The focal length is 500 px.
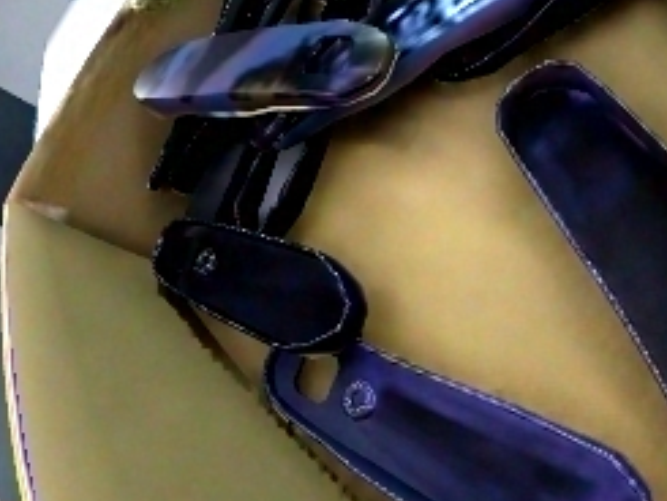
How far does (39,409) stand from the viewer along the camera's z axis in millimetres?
71

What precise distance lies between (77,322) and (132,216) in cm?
9.9

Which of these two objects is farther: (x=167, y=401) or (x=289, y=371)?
(x=289, y=371)

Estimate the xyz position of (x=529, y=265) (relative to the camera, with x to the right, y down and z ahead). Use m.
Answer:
(0.043, 0.004, 0.103)

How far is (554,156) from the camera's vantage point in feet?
0.344

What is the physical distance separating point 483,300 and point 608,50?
7.0cm

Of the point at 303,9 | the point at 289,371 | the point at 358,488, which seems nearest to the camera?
the point at 358,488

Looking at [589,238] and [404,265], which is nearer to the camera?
[589,238]

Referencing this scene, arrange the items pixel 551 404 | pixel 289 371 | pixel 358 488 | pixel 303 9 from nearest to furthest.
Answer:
pixel 551 404 < pixel 358 488 < pixel 289 371 < pixel 303 9

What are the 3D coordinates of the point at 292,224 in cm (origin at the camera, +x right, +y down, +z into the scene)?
(-1.3, -0.8, 16.1)

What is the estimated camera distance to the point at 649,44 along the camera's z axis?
3.79 inches

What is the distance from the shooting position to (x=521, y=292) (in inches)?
4.01

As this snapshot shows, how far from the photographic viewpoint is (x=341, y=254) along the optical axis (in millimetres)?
144

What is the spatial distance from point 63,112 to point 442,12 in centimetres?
14.4

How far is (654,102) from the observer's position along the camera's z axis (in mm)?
92

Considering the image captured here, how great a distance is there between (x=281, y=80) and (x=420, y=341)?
0.073 metres

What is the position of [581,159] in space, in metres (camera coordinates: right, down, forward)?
(0.055, -0.020, 0.100)

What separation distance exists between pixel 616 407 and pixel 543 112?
2.73 inches

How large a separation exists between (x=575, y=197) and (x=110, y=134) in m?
0.171

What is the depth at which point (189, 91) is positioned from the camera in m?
0.140

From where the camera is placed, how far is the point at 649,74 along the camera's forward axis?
9.5cm

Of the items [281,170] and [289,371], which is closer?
[289,371]

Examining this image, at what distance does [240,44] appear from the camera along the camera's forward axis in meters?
0.137
